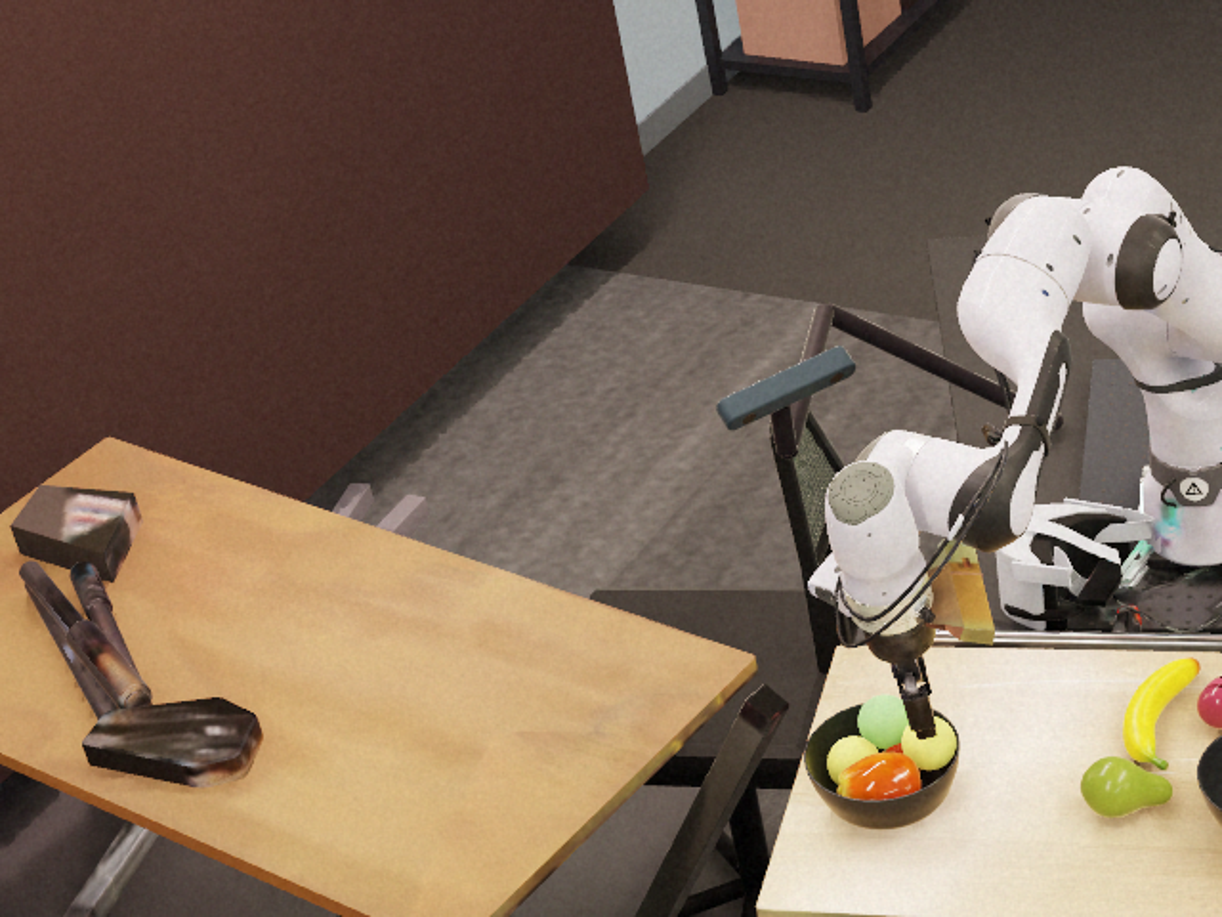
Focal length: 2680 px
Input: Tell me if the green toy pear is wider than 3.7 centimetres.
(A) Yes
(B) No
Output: (A) Yes
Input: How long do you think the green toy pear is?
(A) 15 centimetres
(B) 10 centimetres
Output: (B) 10 centimetres
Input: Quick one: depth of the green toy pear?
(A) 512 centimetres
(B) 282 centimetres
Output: (B) 282 centimetres
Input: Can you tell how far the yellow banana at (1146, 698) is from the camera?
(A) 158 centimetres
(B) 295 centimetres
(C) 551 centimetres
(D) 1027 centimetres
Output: (B) 295 centimetres
